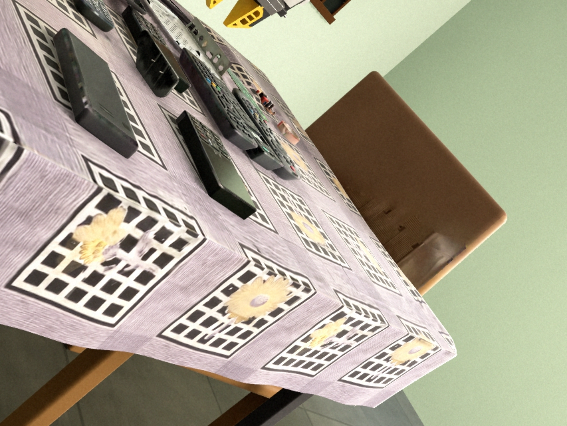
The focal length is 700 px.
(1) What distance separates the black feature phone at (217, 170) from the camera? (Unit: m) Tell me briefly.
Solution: 0.656 m, roughly.
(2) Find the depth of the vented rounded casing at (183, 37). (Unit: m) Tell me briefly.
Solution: Around 1.081 m.
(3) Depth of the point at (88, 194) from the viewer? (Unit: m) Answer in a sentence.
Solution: The depth is 0.455 m.
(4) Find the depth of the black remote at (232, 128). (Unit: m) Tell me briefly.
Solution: Roughly 0.836 m from the viewpoint.
